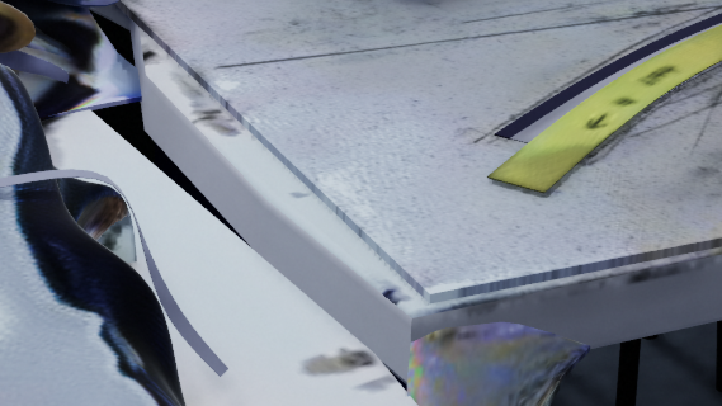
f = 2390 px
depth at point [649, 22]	5.1 ft.
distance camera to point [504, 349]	4.0 ft.
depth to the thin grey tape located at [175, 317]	3.8 ft.
